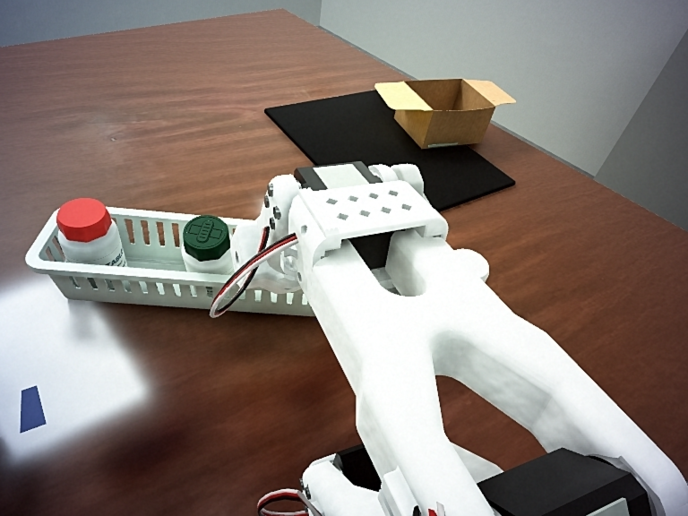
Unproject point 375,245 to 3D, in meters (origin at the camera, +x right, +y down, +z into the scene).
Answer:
(0.012, -0.004, 0.171)

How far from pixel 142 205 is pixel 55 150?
0.152 meters

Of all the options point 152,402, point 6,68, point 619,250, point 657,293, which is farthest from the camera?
point 6,68

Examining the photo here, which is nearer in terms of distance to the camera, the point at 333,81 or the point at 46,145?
the point at 46,145

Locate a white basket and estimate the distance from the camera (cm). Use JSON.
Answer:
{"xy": [149, 273], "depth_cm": 37.5}

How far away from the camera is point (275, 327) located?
1.385ft

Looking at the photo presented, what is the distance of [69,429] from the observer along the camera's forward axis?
33.4 cm

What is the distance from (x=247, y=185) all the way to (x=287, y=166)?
2.64 inches

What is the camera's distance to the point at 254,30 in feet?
2.997

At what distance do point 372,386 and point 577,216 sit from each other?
59.2cm

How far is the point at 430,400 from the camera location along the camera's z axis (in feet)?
0.368

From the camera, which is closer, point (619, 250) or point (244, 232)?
point (244, 232)

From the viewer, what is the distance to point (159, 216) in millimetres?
424

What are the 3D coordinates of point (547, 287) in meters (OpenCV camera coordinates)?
(0.224, 0.032, 0.511)

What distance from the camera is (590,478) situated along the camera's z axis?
3.96 inches

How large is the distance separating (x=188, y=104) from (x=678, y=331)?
680mm

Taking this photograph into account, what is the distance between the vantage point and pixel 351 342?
13.1 cm

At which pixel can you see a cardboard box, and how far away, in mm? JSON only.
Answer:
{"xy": [440, 99], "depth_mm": 734}

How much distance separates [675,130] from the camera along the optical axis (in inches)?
61.56
